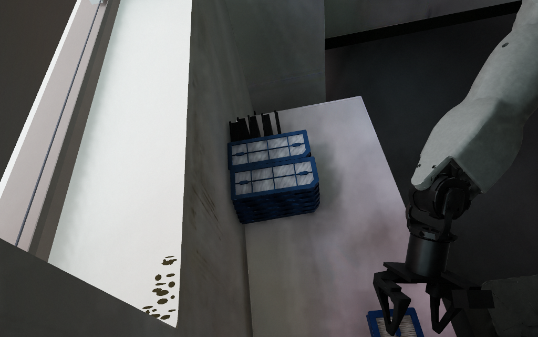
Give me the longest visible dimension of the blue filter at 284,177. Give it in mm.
About 206 mm.
